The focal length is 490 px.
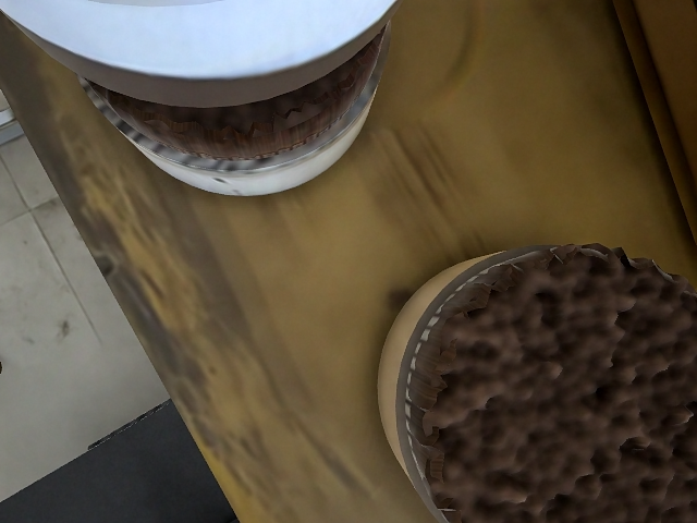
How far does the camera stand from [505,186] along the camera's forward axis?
188mm

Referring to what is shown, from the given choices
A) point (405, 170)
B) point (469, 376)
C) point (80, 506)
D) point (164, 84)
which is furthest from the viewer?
point (80, 506)

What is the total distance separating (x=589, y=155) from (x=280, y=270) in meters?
0.129

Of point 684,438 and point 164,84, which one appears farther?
point 684,438

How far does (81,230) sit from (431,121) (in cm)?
13.4

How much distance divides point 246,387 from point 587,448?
0.108 metres

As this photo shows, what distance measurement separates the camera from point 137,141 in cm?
14.1

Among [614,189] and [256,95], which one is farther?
[614,189]

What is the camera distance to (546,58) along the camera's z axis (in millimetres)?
194

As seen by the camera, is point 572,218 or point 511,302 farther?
point 572,218

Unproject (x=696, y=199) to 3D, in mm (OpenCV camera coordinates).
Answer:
(129, -23, 180)

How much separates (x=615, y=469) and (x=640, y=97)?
0.149 meters

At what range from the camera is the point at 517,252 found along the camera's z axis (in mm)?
150

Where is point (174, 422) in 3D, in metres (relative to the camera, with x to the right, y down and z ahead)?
(-0.263, 0.243, 0.737)

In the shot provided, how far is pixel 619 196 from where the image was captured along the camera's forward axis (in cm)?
19.2

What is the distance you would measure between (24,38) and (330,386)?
0.546ft

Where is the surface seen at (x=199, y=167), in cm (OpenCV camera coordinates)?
(-4.3, -2.8, 14.2)

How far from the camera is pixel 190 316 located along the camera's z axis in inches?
6.78

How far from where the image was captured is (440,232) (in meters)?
0.184

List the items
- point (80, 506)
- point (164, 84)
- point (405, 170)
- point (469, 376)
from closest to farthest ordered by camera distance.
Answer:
point (164, 84), point (469, 376), point (405, 170), point (80, 506)

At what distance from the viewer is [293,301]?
0.176 m

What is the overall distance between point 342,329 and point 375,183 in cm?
5.6

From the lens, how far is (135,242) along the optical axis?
17.3 centimetres
